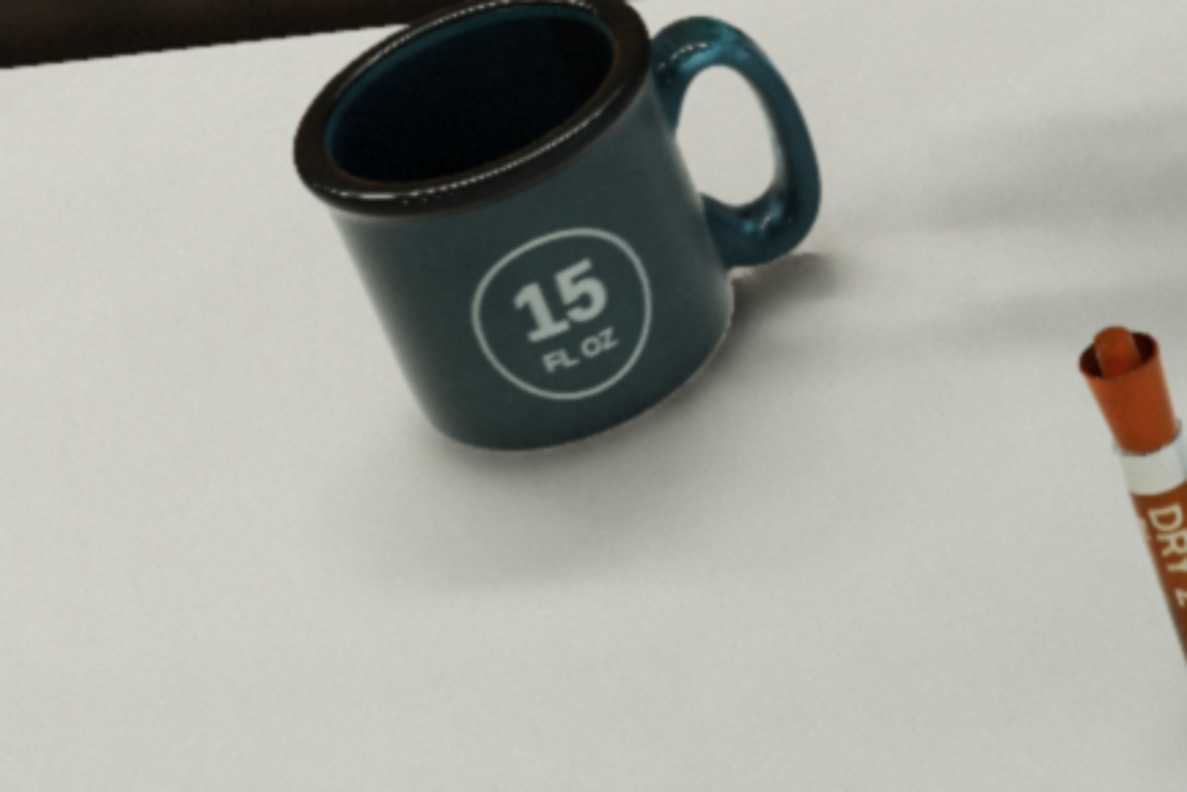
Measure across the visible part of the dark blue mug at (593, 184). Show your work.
Physical size ≈ 13.0 cm
Edge pixels: (368, 301), (788, 84)
Apparent size = sqrt((788 - 368)^2 + (301 - 84)^2) = 473 px
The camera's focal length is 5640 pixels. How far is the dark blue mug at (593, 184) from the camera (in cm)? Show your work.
Distance from the camera = focal length * physical size / apparent size = 5640 * 13.0 / 473 = 155.0 cm
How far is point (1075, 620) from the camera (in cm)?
141.6
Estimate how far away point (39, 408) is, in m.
1.67
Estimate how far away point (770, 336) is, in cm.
157.1
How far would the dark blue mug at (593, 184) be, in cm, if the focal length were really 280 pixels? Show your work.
Distance from the camera = focal length * physical size / apparent size = 280 * 13.0 / 473 = 7.7 cm
